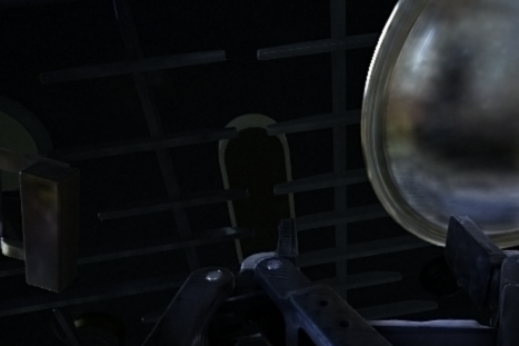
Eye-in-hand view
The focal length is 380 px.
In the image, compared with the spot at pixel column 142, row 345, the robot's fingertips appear higher.
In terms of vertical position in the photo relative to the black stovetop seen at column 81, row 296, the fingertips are further up.
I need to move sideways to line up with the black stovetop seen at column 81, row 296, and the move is 242 mm left.
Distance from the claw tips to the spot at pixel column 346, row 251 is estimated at 226 mm.
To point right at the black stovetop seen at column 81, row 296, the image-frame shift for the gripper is down.
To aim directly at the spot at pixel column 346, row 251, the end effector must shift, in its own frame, down.
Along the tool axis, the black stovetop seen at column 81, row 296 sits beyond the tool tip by 149 mm.
